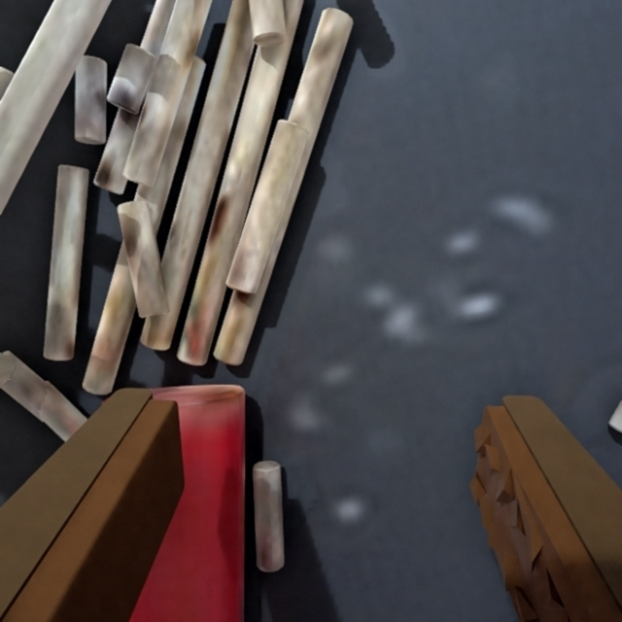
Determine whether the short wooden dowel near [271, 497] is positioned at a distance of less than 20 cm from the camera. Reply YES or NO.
YES
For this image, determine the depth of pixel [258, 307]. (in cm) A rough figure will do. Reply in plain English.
About 9 cm.
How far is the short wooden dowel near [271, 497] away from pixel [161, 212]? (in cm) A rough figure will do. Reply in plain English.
Somewhere around 5 cm.
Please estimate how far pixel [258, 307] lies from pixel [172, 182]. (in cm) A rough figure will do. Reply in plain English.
That's roughly 3 cm.
